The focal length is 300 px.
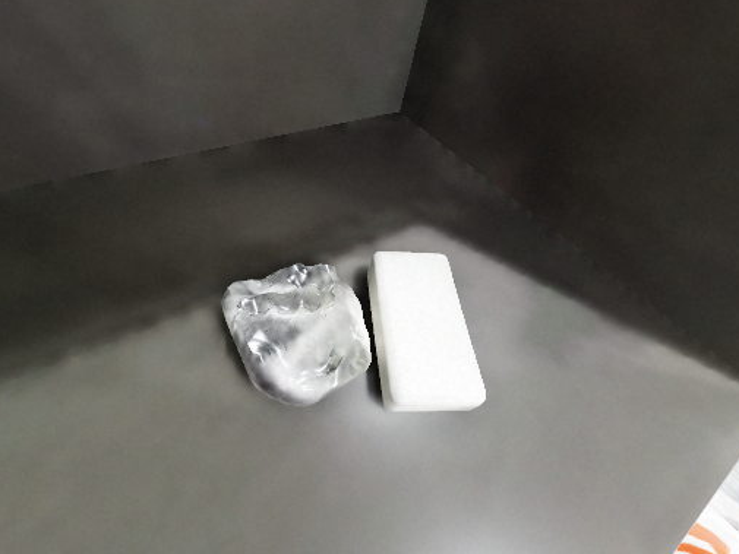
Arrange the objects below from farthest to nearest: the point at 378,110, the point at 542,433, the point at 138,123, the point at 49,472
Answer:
1. the point at 378,110
2. the point at 138,123
3. the point at 542,433
4. the point at 49,472

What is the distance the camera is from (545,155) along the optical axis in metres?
0.136

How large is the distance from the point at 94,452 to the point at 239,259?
6.5 centimetres

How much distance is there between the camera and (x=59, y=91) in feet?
0.313

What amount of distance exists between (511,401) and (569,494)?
0.023m

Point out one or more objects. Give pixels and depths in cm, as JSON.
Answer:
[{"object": "crumpled wrapper", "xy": [313, 332], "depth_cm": 7.5}]

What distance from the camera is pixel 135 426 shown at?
0.222 feet

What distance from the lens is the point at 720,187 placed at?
10.2 cm

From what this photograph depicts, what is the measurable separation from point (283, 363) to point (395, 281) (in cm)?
4.1

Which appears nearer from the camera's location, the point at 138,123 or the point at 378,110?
the point at 138,123

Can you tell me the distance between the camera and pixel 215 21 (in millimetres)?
109

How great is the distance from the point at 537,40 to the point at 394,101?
0.080m

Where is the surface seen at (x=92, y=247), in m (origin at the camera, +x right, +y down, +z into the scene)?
(-0.097, -0.010, 0.095)

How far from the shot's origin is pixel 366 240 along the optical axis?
12.1cm

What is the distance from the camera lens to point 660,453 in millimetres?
91

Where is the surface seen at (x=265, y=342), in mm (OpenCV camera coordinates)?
(-27, 17, 73)

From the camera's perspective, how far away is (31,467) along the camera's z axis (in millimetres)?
59

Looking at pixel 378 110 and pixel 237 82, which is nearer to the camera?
pixel 237 82
